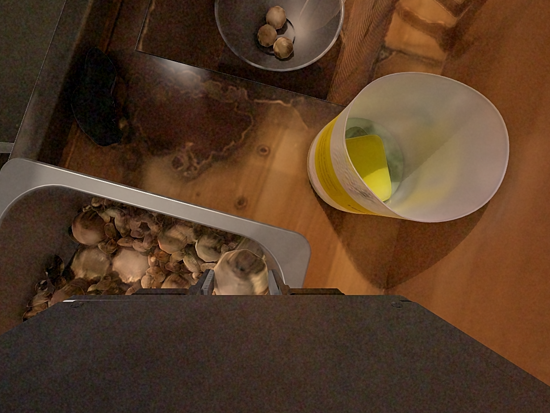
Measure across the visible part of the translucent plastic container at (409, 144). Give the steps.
Physical span: about 16.0 cm
Endpoints: (400, 218), (418, 72)
Span in pixels = sqrt((418 - 400)^2 + (218 - 72)^2) = 147 px
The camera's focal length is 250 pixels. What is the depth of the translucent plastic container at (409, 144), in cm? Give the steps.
Distance = focal length * physical span / span in pixels = 250 * 16.0 / 147 = 27.2 cm
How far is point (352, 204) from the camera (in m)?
0.303
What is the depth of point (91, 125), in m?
0.382
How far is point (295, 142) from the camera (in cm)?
40.1
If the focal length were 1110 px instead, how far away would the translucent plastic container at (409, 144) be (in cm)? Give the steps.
Distance = focal length * physical span / span in pixels = 1110 * 16.0 / 147 = 120.8 cm
